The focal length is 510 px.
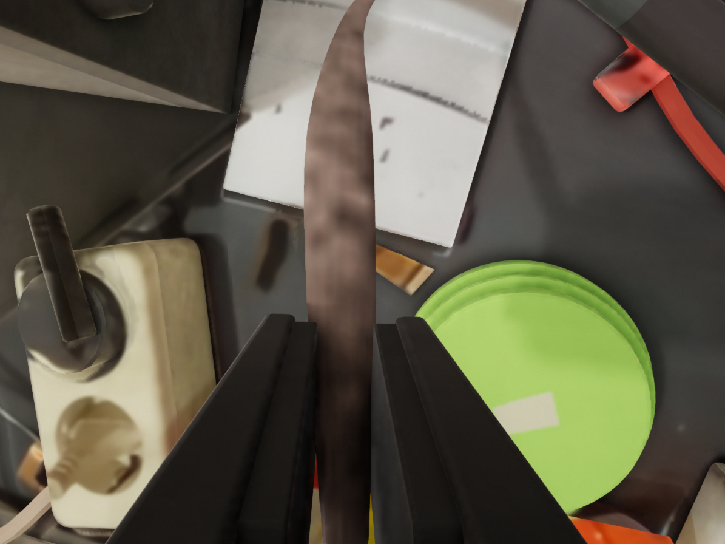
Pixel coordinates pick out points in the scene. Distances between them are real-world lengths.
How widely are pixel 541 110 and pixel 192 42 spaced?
0.12 meters

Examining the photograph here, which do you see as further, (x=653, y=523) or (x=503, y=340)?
(x=653, y=523)

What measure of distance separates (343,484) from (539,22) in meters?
0.16

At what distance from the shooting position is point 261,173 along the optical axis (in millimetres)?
188

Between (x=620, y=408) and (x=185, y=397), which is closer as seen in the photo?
(x=620, y=408)

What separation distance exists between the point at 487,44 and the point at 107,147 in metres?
0.15

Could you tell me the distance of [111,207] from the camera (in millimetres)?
212

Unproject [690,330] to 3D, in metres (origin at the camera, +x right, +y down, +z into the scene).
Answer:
(0.108, 0.019, 0.167)

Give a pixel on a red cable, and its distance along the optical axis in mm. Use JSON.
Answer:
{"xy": [625, 69], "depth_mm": 155}

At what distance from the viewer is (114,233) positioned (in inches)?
8.38

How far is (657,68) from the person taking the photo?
153 millimetres

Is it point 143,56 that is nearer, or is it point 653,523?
point 143,56

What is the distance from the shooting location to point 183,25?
156 millimetres

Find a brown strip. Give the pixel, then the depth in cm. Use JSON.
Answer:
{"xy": [410, 275], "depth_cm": 18.4}

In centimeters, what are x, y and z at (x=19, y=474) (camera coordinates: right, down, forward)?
(-16.1, 9.5, 24.0)

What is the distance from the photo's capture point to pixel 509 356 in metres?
0.15

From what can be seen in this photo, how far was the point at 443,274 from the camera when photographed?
18.4 cm

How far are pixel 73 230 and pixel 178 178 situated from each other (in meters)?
0.06

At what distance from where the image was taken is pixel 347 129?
8.7 cm
